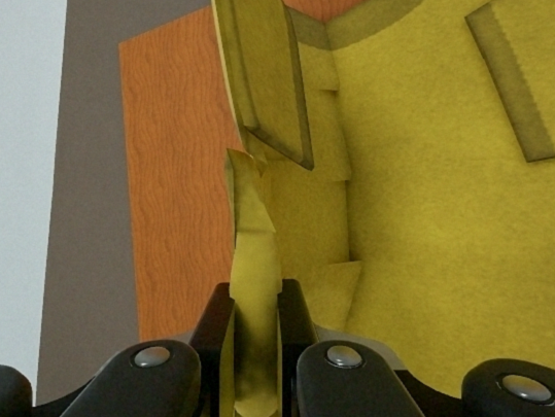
Q1. Please tell me the depth of the spot at pixel (471, 255) as seen from the camera. (Unit: centimeters) A rough figure will do. Spell it out.
A1. twenty-one centimetres

Q2. Figure out whether the spot at pixel (152, 323) or the spot at pixel (221, 99) is nearer the camera.
A2. the spot at pixel (221, 99)

Q3. depth from camera for the spot at pixel (532, 69)
(Unit: centimeters) A rough figure will do. Spell it out.
A3. eighteen centimetres

Q4. How far into the scene is the spot at pixel (483, 120), counting from the camera? (Unit: centimeters) A rough figure will do. Spell it out.
A4. twenty centimetres

Q5. Judging by depth only, is the spot at pixel (487, 177) nearer to the viewer than the spot at pixel (174, 192)?
A5. yes

Q6. how far is the spot at pixel (487, 177) from the spot at pixel (532, 69) in real life
(Unit: centimeters) A rough figure will do. Spell it out.
A6. seven centimetres

